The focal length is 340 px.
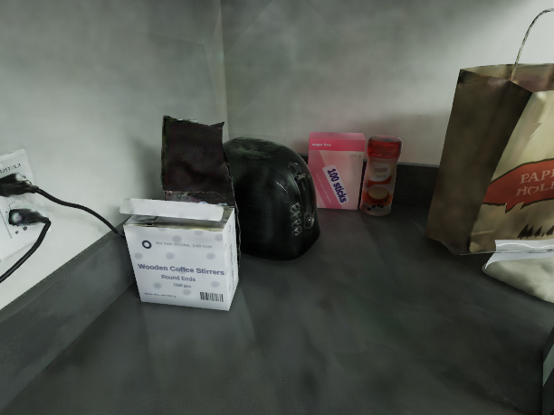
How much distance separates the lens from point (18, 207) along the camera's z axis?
1.198 ft

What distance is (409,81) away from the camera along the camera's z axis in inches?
28.60

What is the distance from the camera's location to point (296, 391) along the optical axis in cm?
40.2

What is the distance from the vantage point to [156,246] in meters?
0.469

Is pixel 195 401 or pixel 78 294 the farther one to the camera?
pixel 78 294

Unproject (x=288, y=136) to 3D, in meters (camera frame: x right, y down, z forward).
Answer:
(0.025, -0.181, 0.855)

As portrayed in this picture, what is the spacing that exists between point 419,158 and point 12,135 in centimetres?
76.0

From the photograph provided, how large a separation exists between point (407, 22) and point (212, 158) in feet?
1.662

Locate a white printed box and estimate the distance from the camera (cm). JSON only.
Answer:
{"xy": [162, 231], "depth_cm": 45.6}

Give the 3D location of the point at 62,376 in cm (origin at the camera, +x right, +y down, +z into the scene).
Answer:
(-26.9, 21.0, 41.0)

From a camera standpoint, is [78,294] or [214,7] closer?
[78,294]

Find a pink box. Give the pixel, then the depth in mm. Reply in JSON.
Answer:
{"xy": [339, 150], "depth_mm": 737}

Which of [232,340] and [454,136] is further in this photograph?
[454,136]

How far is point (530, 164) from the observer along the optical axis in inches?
19.45

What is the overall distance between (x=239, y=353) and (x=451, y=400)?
0.253 metres

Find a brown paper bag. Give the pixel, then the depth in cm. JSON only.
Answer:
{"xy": [500, 163], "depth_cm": 48.9}

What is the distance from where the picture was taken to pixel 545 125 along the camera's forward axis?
18.09 inches

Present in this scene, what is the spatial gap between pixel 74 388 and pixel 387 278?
47.8 cm

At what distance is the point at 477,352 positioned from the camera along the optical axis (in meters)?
0.458

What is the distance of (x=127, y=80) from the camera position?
1.665ft
